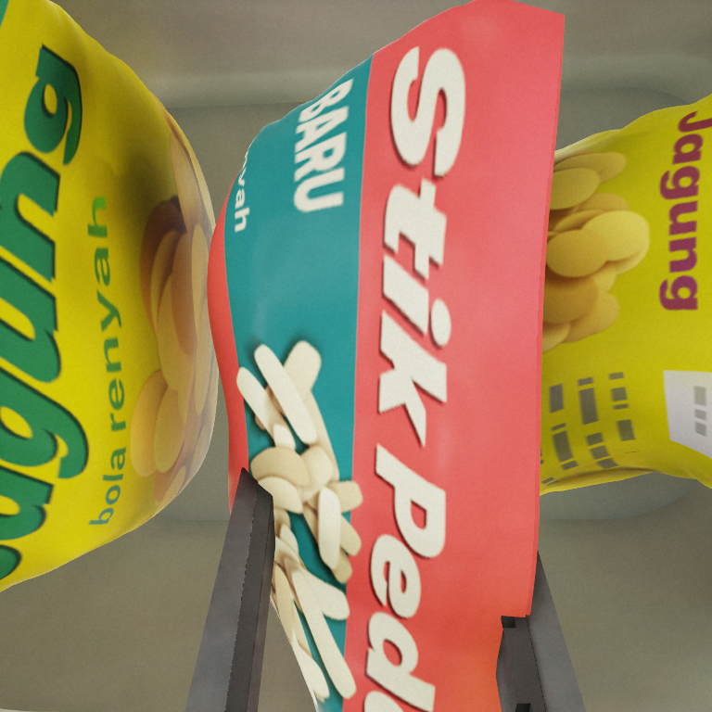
From where the picture was taken, the red snack bag near (396, 357) is about 4.4 inches away.
In this image, the depth of the spot at (35, 422) is roughly 5.4 inches.
The z-distance from the camera to the spot at (482, 514) is 4.4 inches.
From the lens, the spot at (38, 258) is about 5.3 inches away.
Along the camera's viewing axis, the spot at (502, 188) is 3.8 inches out.
The depth of the spot at (165, 562) exceeds that of the spot at (408, 188) by 5.3 inches.
